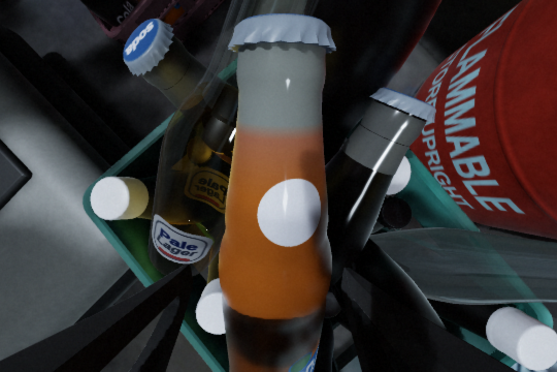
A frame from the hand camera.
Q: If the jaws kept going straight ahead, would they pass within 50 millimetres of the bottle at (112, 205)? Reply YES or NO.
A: NO
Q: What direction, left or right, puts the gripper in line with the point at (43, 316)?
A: Left
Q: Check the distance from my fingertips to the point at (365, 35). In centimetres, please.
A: Approximately 11.5 centimetres
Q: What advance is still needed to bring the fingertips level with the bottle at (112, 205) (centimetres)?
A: Approximately 3.9 centimetres
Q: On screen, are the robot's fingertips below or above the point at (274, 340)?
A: Above
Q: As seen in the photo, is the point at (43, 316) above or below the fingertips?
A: Below
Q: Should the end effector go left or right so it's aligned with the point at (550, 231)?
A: Right
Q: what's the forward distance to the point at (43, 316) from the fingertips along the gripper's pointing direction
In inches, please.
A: Approximately 3.1 inches
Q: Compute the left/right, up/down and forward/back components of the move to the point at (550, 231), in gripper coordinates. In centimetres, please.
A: Right by 29.3 centimetres, then down by 3.9 centimetres, then forward by 10.8 centimetres
